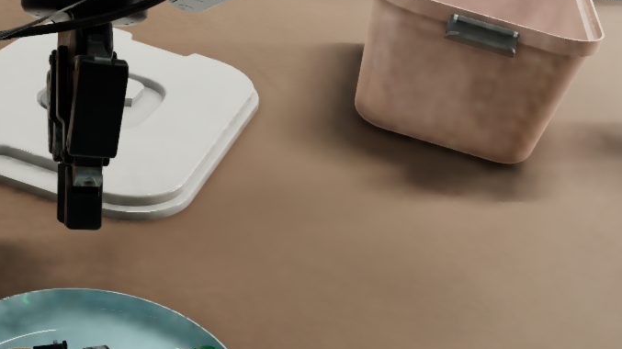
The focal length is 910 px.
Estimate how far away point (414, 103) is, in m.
0.898
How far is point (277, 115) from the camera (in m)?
0.905
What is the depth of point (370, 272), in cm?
70.4
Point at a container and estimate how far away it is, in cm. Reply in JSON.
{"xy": [448, 32], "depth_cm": 81.3}
